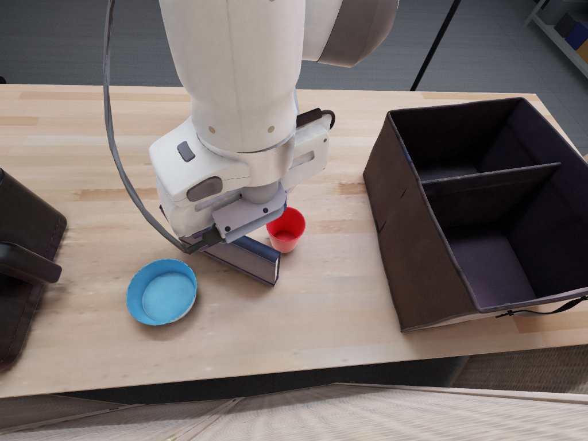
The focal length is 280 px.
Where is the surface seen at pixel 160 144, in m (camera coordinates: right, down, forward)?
(-0.117, -0.066, 0.248)

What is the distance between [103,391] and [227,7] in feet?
4.659

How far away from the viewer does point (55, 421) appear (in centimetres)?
65.3

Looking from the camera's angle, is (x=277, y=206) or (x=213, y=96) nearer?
(x=213, y=96)

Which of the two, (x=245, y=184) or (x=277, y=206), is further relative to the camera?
(x=277, y=206)

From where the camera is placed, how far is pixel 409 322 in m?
0.509

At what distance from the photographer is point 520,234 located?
62.5 cm

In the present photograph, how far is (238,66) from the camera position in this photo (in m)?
0.161

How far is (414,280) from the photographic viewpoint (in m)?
0.474

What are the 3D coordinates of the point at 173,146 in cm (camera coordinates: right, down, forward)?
(-10.3, -6.3, 24.4)

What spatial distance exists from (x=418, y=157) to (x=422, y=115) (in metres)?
0.144

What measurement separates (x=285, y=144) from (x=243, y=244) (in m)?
0.248

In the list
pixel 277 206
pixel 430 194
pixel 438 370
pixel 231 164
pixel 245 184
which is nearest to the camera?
pixel 231 164

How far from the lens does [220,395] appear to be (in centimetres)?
112.5

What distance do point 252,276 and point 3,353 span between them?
0.399 metres

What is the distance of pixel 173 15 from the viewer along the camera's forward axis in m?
0.148

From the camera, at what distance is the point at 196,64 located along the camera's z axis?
6.47 inches
